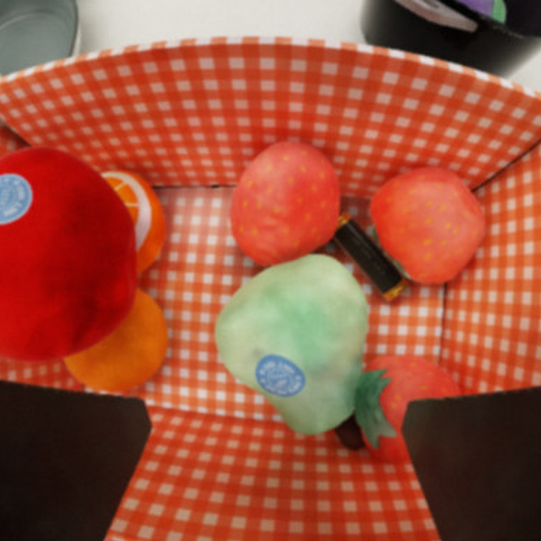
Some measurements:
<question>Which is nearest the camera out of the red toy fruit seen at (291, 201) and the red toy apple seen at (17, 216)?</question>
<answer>That would be the red toy apple.</answer>
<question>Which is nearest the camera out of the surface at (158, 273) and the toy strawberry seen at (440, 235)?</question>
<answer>That would be the toy strawberry seen at (440, 235).</answer>
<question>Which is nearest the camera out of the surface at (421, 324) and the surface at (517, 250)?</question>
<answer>That would be the surface at (517, 250).</answer>
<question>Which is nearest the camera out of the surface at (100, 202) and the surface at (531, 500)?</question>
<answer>That would be the surface at (531, 500).</answer>
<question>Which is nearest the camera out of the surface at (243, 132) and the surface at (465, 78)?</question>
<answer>That would be the surface at (465, 78).</answer>
